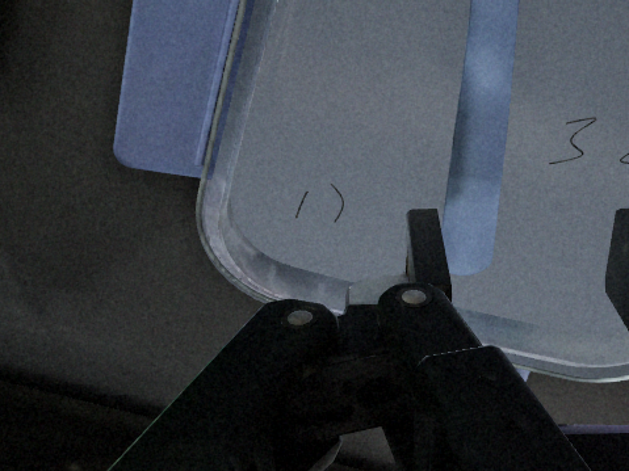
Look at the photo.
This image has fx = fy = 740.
| pixel (28, 407) left-right relation to gripper | left |
| fingertips to the blue fork along approach axis | 1.5 inches |
| Tool tip up/down in camera frame to the blue fork | up |
| measured fingertip distance to pixel (192, 316) | 5.5 inches |
| left-right and up-down from the gripper axis to pixel (5, 352) | 6.7 inches left and 3.3 inches down |
| forward gap from the fingertips along the gripper's axis to pixel (5, 352) | 3.1 inches |
